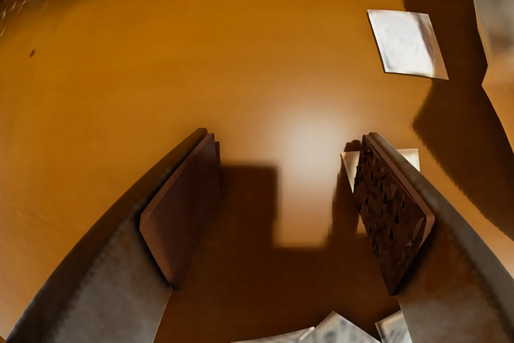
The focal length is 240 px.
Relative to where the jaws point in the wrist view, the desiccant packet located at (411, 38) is 2.0 inches up.
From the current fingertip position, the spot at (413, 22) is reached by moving 2.5 inches to the right, 2.4 inches up and 1.6 inches forward.
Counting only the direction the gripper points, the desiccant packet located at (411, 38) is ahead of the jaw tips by 1.4 inches.
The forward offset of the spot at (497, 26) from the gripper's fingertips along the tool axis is 0.3 inches.
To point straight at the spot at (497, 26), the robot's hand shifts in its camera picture up.
